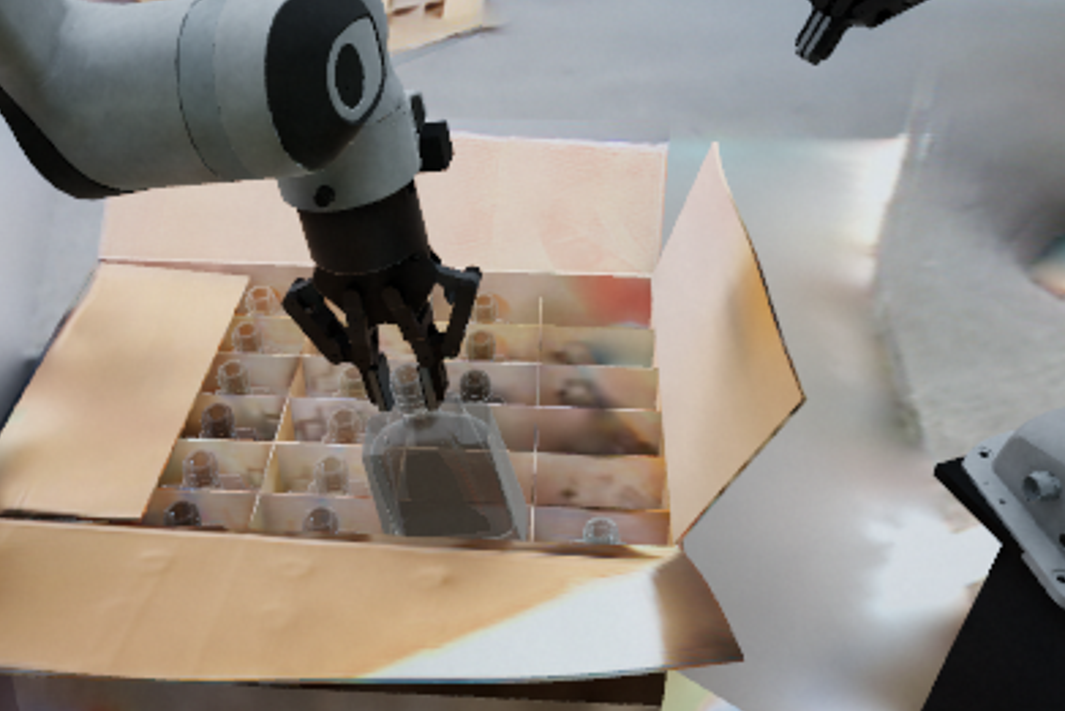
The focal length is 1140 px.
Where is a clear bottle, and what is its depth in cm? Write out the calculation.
Location: (409, 464)
Endpoints: (362, 447), (506, 453)
Size in the image = sqrt((506 - 362)**2 + (453 - 447)**2) = 144 px
Real size ~ 10.4 cm
Distance from the camera = focal length * real size / size in the image = 1140 * 10.4 / 144 = 82.3 cm
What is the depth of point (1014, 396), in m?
2.175
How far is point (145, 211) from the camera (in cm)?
114.0
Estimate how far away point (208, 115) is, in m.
0.541
